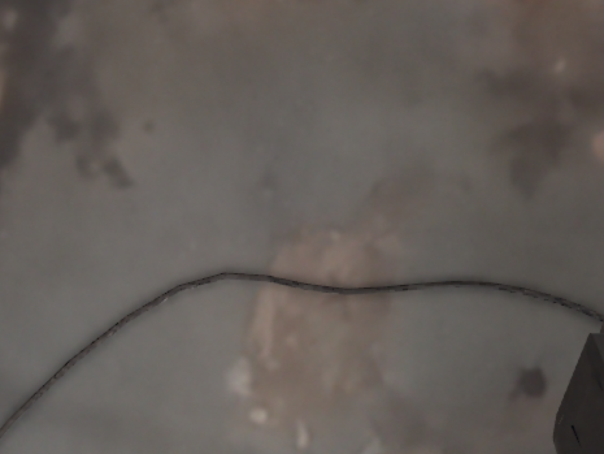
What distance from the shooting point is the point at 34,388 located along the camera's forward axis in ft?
2.412

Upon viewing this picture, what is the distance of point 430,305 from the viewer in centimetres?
75.7

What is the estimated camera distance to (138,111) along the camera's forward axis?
0.772 m

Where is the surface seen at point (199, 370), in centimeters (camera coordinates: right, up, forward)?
(-9.7, -13.6, 74.2)

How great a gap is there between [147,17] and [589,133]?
455 millimetres

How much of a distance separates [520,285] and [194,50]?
0.395m

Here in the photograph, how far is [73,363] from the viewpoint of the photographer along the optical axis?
733 millimetres

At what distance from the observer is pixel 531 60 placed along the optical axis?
790 millimetres

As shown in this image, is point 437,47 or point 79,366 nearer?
point 79,366

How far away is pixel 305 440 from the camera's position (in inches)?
29.01

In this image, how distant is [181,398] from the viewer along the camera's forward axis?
0.738 metres

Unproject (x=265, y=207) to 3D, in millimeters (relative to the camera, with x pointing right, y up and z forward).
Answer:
(-36, 19, 764)

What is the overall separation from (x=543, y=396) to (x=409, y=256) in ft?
0.595

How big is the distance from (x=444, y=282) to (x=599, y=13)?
31.8cm

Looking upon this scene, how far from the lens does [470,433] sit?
0.742 metres
